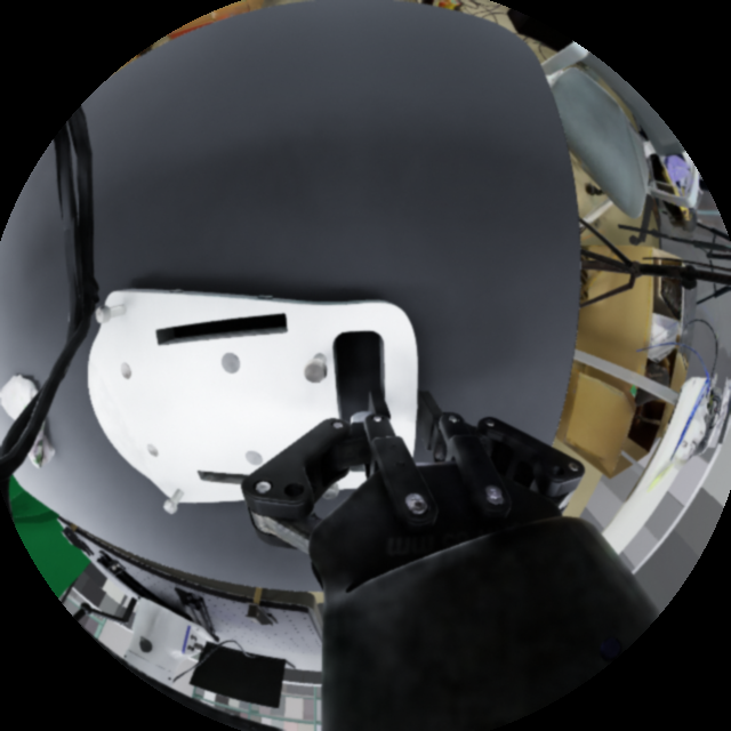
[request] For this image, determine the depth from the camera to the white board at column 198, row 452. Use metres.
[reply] 0.165 m
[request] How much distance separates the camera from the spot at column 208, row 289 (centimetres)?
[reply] 15.2 cm
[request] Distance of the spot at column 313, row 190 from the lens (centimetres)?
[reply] 13.8 cm
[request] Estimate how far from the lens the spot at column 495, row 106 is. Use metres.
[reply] 0.118 m
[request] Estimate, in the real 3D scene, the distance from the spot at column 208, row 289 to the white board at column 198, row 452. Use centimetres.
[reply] 11.9 cm
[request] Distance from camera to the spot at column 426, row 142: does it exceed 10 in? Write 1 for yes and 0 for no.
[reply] 0
